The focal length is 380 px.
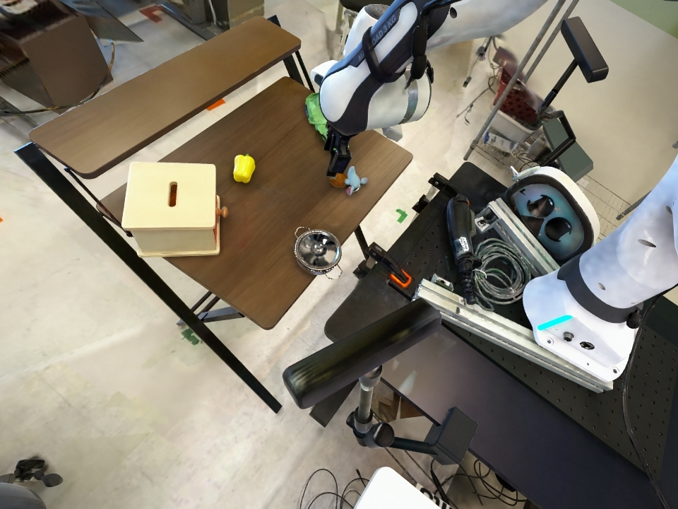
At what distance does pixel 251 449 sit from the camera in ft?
4.109

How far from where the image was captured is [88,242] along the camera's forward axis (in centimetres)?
152.5

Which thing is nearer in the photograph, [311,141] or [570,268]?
[570,268]

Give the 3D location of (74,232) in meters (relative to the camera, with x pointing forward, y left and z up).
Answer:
(1.538, 0.998, 0.084)

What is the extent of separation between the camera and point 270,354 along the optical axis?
141.3 cm

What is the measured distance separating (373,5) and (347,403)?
120.7 cm

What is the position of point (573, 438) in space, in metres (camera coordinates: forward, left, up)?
(0.653, -0.427, -0.334)

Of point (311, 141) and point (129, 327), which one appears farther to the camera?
point (129, 327)

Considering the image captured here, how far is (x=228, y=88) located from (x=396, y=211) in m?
1.121

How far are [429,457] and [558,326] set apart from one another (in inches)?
35.18

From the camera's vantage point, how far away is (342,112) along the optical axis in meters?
0.543

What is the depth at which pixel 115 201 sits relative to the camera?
834 millimetres

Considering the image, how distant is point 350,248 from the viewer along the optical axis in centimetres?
169.7

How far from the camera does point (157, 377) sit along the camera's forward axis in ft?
4.334

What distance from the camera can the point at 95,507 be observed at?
1130 millimetres

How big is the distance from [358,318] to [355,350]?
1.116 feet

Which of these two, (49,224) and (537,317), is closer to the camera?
(537,317)
